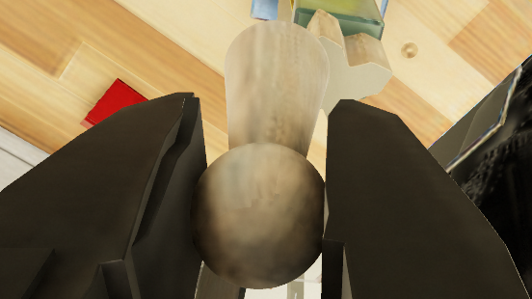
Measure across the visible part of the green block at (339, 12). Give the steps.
True size ≈ 2.9 cm
Edges: (294, 5), (383, 20)
Size in the image = sqrt((383 - 294)^2 + (20 - 5)^2) = 90 px
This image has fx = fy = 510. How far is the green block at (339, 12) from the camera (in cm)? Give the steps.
Distance = focal length * true size / size in the image = 510 * 2.9 / 90 = 16.4 cm
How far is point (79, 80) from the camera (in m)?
0.28
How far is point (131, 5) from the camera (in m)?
0.26
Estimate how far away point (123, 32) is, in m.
0.27
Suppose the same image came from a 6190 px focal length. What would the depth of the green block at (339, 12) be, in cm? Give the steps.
Distance = focal length * true size / size in the image = 6190 * 2.9 / 90 = 199.5 cm
